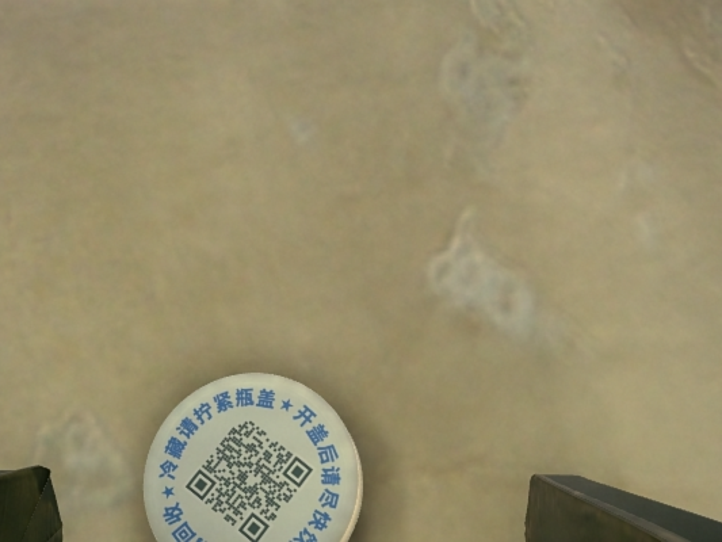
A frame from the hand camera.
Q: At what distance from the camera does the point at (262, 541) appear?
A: ~119 mm.
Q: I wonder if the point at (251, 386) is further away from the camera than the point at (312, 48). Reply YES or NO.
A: NO.
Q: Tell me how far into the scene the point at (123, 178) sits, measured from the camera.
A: ~151 mm.
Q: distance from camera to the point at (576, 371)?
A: ~141 mm.
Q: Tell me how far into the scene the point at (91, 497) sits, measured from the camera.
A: ~136 mm.
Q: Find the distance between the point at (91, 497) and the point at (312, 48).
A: ~83 mm.
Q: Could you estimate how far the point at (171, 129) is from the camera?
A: ~154 mm.
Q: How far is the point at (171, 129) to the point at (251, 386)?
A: ~52 mm.
